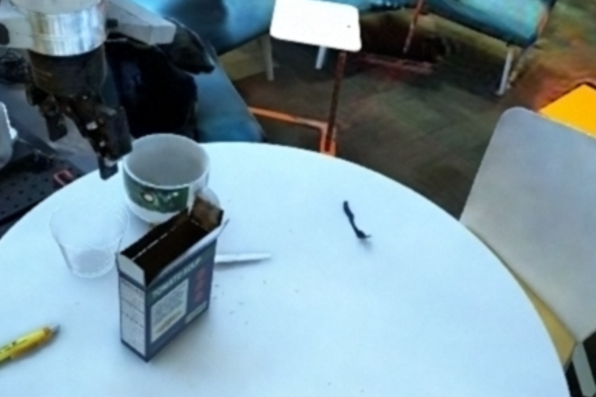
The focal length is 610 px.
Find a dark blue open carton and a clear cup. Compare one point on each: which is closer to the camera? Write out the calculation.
Dark blue open carton: at (183, 255), depth ≈ 63.1 cm
Clear cup: at (92, 228), depth ≈ 81.3 cm
Compare the depths: 63.1 < 81.3
Answer: dark blue open carton
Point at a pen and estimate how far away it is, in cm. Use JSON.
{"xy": [30, 339], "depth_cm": 68.9}
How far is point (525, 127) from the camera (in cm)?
131.6
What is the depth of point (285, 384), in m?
0.716
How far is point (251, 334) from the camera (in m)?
0.759
